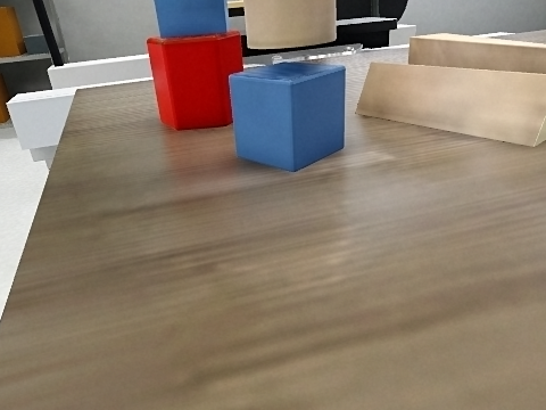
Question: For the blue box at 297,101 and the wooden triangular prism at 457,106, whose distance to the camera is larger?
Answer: The wooden triangular prism.

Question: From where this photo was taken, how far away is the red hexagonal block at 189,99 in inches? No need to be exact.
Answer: 7 inches.

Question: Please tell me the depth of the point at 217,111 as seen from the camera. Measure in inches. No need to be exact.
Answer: 7 inches.

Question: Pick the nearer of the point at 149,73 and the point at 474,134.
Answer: The point at 474,134.

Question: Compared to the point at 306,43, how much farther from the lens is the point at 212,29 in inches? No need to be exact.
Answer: 2 inches.

